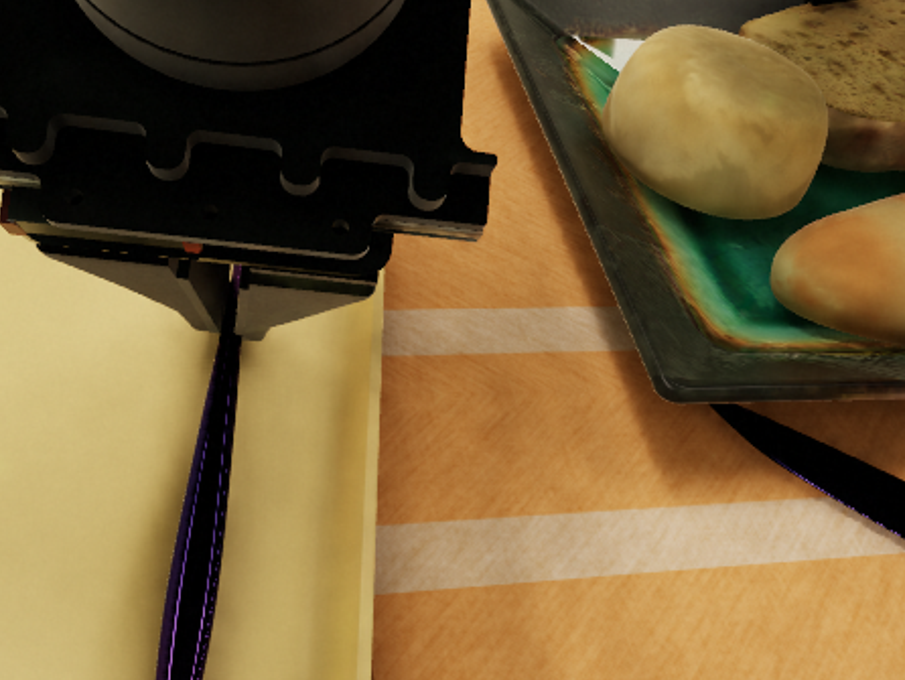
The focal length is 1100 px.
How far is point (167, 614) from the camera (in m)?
0.202
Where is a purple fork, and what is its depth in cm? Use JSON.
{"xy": [199, 601], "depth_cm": 20.4}
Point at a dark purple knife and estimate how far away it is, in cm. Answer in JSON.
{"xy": [887, 508], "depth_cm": 25.9}
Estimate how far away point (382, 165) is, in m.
0.173
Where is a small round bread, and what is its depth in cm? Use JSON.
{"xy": [686, 114], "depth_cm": 30.5}
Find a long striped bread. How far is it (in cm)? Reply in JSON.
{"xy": [889, 264], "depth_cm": 27.9}
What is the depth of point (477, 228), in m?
0.176
